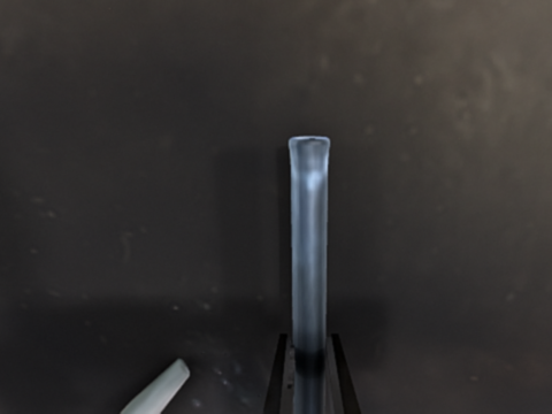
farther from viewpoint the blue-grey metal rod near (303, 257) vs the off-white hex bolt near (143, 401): the off-white hex bolt
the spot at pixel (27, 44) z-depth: 6.0 inches
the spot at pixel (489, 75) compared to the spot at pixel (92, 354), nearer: the spot at pixel (489, 75)
